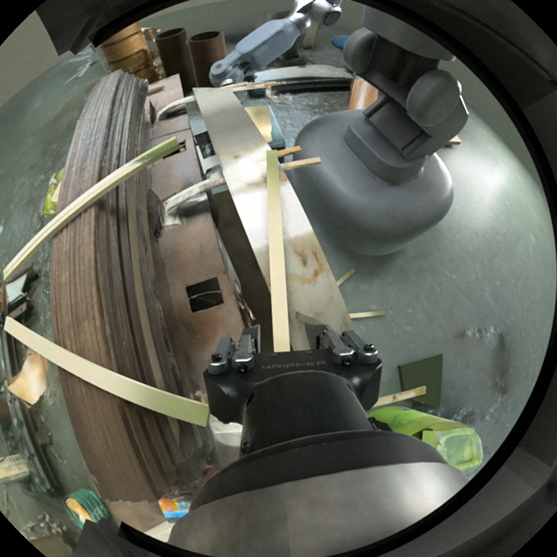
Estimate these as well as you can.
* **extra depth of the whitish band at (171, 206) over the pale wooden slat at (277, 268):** 2.2 in
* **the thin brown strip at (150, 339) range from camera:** 7.3 in
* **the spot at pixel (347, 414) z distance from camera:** 2.5 in
